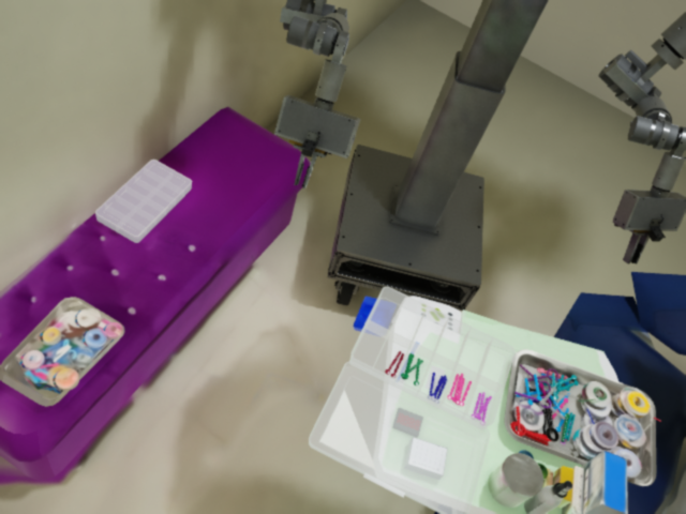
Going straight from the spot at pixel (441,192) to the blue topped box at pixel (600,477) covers one hundred twenty-three centimetres.
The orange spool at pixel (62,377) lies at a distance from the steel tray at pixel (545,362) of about one hundred twenty-four centimetres.
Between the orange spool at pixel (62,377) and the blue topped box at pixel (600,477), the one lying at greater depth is the orange spool.
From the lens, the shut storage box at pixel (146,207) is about two hundred twenty-one centimetres away.
